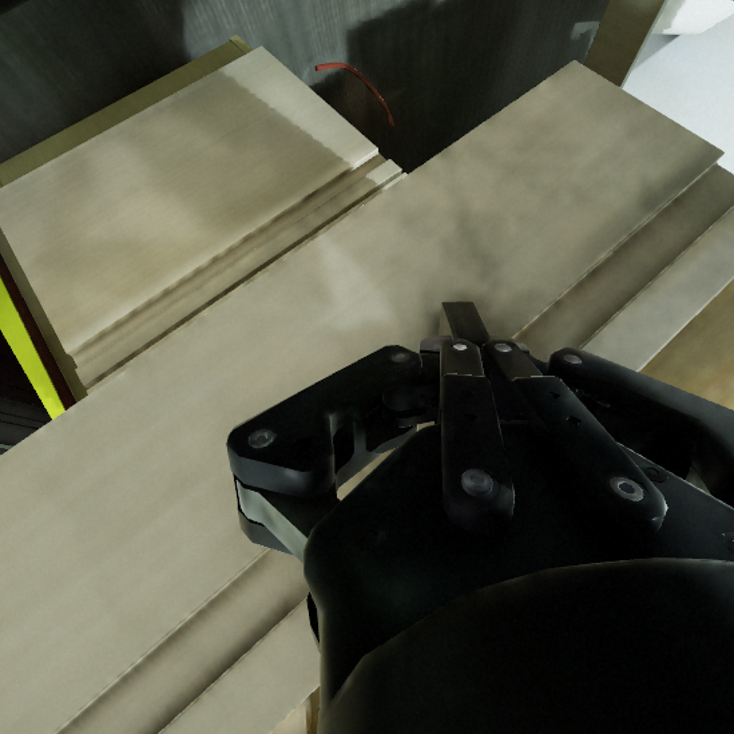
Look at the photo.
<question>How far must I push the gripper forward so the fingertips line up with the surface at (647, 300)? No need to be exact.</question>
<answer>1 cm.</answer>
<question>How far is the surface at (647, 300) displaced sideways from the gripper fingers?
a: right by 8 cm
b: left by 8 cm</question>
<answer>a</answer>
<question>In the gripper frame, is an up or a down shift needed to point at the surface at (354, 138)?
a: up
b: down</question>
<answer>a</answer>
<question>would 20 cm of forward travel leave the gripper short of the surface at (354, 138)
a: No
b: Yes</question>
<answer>b</answer>
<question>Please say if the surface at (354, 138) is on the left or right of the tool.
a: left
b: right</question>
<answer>a</answer>
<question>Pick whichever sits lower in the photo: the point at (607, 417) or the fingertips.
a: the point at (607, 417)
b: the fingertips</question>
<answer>a</answer>
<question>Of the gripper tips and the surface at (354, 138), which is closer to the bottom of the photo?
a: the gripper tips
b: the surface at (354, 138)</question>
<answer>a</answer>
